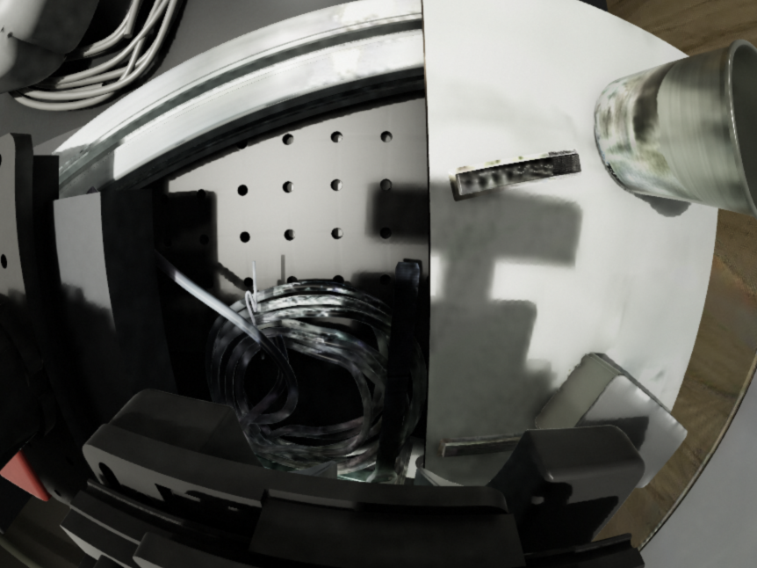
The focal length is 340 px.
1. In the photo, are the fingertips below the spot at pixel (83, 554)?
no
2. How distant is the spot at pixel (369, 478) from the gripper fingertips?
0.060 m
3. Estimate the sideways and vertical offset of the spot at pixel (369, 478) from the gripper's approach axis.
left: 0.008 m / down: 0.048 m
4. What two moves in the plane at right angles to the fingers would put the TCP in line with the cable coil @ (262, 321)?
left: 0.058 m / up: 0.059 m
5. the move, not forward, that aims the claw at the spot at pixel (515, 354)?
right: 0.063 m / up: 0.049 m
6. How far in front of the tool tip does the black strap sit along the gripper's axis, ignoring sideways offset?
0.052 m
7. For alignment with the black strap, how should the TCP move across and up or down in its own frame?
right: 0.012 m / up: 0.064 m
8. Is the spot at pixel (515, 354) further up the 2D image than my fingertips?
yes
